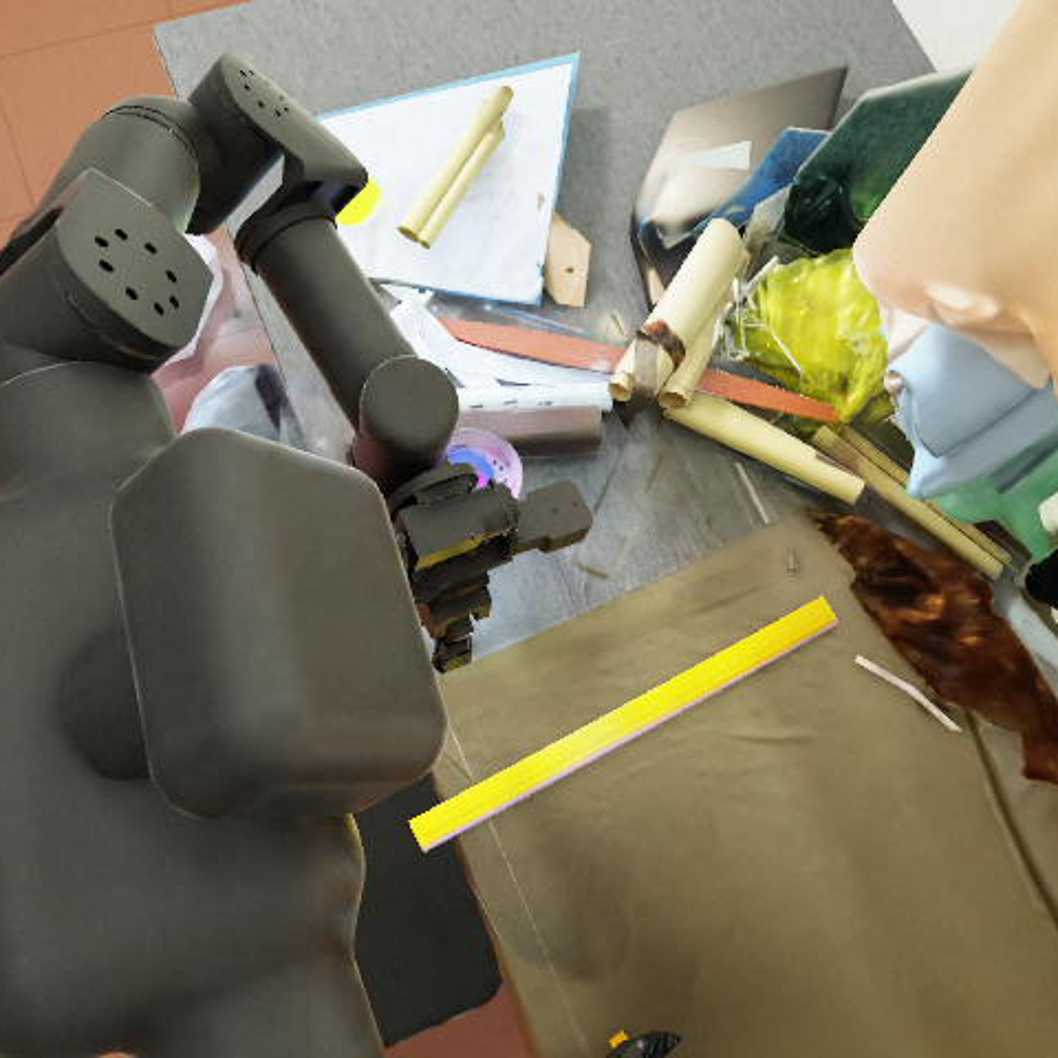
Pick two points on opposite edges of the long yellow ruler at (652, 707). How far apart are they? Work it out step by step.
True size ~ 51.3 cm
Endpoints: (416, 836), (831, 610)
Apparent size = sqrt((831 - 416)**2 + (836 - 610)**2) = 473 px
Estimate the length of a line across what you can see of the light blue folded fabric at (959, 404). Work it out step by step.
True size ~ 13.8 cm
Endpoints: (917, 339), (1000, 466)
Apparent size = sqrt((1000 - 917)**2 + (466 - 339)**2) = 152 px
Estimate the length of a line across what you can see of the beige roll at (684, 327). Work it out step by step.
True size ~ 8.0 cm
Endpoints: (652, 312), (715, 343)
Apparent size = sqrt((715 - 652)**2 + (343 - 312)**2) = 70 px
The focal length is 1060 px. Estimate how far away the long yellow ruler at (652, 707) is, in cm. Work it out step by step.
Distance from the camera = focal length * true size / apparent size = 1060 * 51.3 / 473 = 115.0 cm
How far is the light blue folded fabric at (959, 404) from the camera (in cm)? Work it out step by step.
Distance from the camera = focal length * true size / apparent size = 1060 * 13.8 / 152 = 96.2 cm
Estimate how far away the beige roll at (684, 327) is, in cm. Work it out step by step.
Distance from the camera = focal length * true size / apparent size = 1060 * 8.0 / 70 = 121.1 cm
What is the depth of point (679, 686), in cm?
114.0
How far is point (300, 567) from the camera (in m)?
0.40
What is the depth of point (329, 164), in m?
0.81
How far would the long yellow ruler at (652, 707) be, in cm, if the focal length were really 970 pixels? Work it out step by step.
Distance from the camera = focal length * true size / apparent size = 970 * 51.3 / 473 = 105.2 cm
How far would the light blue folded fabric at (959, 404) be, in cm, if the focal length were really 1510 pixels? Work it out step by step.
Distance from the camera = focal length * true size / apparent size = 1510 * 13.8 / 152 = 137.1 cm
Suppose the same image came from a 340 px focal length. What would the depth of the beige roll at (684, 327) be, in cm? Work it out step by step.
Distance from the camera = focal length * true size / apparent size = 340 * 8.0 / 70 = 38.9 cm
